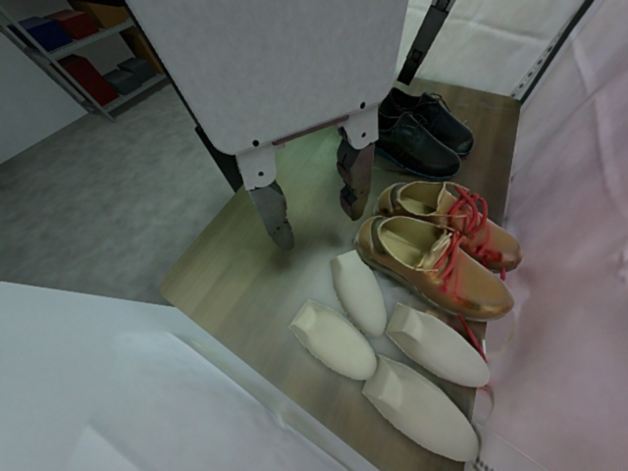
Comparing the point at <181, 54> and the black shoe seen at <391, 140>, the more distant object is the black shoe seen at <391, 140>.
The beige shoe tree seen at <352, 299> and the brown shoe seen at <393, 236> are 150 mm apart.
Of the beige shoe tree seen at <352, 299> and the brown shoe seen at <393, 236>, the one nearer the lens is the beige shoe tree.
From the viewpoint of this photo, the point at <160, 41> is 89 mm away.
